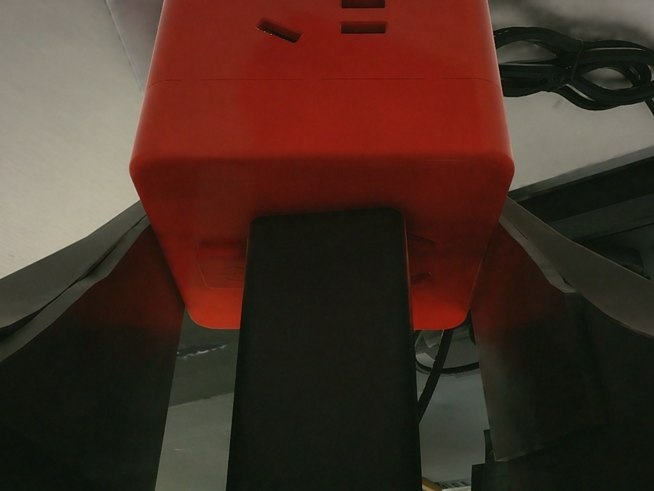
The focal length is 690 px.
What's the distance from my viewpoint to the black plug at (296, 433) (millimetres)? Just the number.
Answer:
92
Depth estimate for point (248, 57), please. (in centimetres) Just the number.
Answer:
11.2
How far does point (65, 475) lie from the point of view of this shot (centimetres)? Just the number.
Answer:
9.3
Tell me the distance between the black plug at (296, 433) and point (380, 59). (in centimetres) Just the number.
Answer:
6.0
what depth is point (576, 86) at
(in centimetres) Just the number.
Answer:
20.4
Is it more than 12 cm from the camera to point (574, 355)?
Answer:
no
